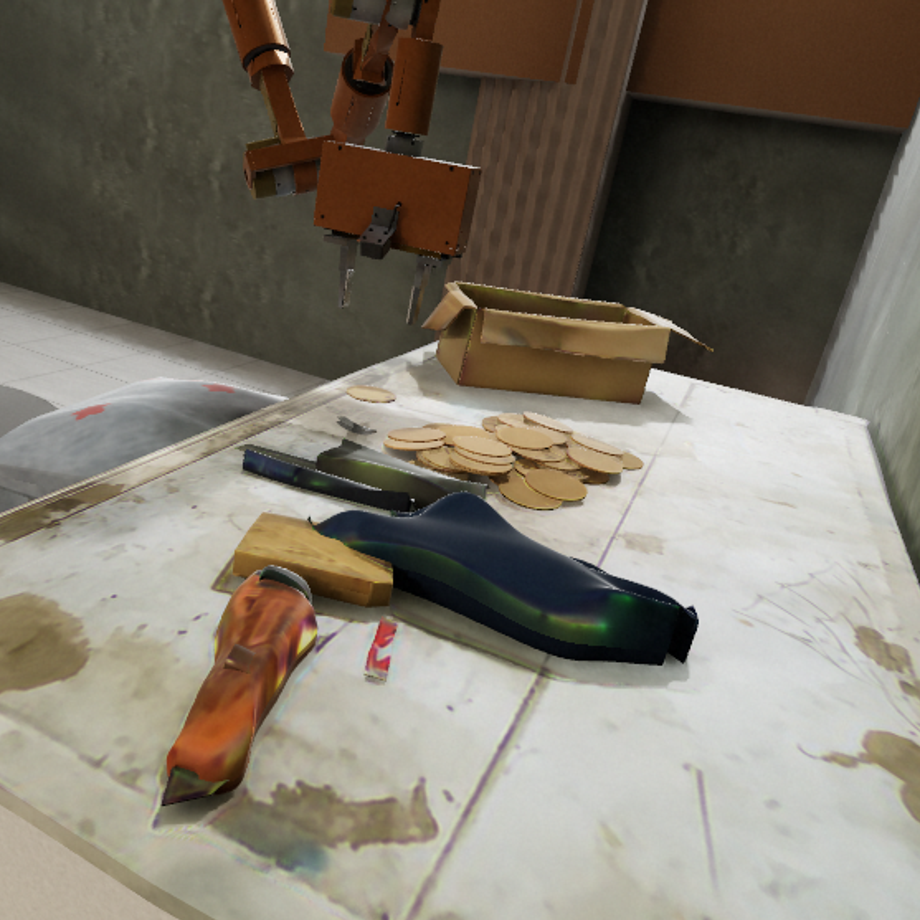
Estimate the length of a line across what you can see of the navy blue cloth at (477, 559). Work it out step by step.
Physical size ≈ 23.1 cm
Endpoints: (364, 510), (688, 651)
Apparent size = √((688 − 364)² + (651 − 510)²) = 353 px
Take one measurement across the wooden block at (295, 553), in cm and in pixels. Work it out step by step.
Physical size ≈ 10.1 cm
Endpoints: (241, 540), (392, 577)
Apparent size = √((392 − 241)² + (577 − 540)²) = 155 px
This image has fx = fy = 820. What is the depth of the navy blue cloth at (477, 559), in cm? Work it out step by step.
Depth = focal length × physical size / apparent size = 820 × 23.1 / 353 = 53.7 cm
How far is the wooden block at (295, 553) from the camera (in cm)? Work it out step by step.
Depth = focal length × physical size / apparent size = 820 × 10.1 / 155 = 53.4 cm
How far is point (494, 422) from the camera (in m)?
0.90
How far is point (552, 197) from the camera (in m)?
2.46
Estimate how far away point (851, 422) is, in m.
1.16
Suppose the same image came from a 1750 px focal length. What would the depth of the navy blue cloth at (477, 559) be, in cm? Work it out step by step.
Depth = focal length × physical size / apparent size = 1750 × 23.1 / 353 = 114.5 cm
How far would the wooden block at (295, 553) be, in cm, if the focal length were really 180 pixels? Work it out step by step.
Depth = focal length × physical size / apparent size = 180 × 10.1 / 155 = 11.7 cm
